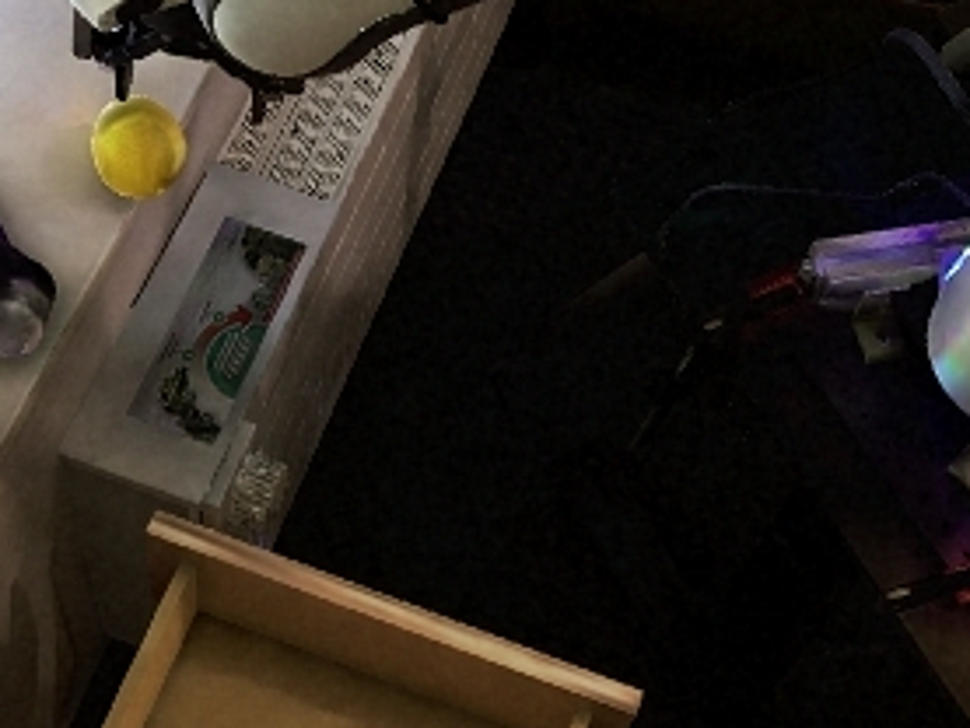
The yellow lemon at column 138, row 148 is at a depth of 134 cm.
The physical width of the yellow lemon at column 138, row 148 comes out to 7 cm.
